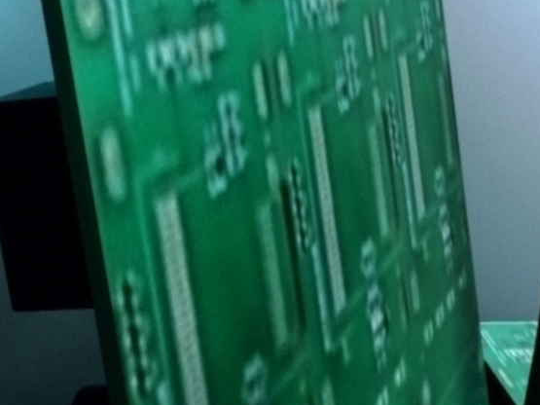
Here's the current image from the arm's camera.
From the lens, the green circuit board at pixel (214, 106) is about 0.129 m away.
Pixel (437, 168) is at a depth of 0.212 m.
The camera sees pixel (126, 234) at a depth of 0.110 m.
Pixel (152, 103) lies at roughly 0.116 m from the camera.
Between pixel (291, 137) and pixel (407, 51), the nearer to the camera turns out to be pixel (291, 137).
